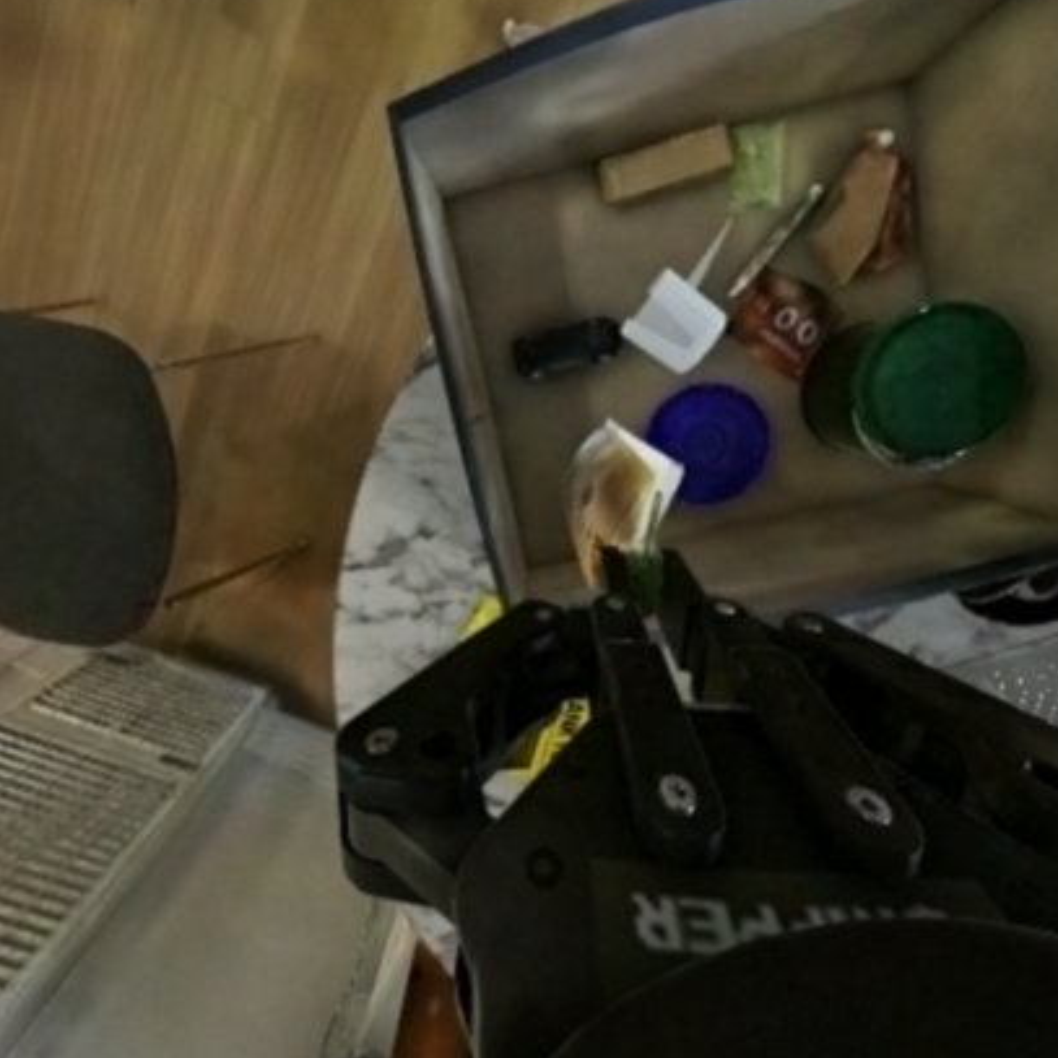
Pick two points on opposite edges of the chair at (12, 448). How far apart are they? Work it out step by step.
True span ≈ 44.5 cm
Edges: (12, 309), (12, 634)
Span in pixels = 634 − 309 = 325 px
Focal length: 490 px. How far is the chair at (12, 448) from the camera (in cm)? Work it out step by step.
Depth = focal length × true span / span in pixels = 490 × 44.5 / 325 = 67.1 cm
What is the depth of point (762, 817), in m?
0.071
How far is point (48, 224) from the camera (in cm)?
100.9
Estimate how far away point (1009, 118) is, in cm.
25.0
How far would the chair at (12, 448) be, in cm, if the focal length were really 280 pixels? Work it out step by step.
Depth = focal length × true span / span in pixels = 280 × 44.5 / 325 = 38.3 cm
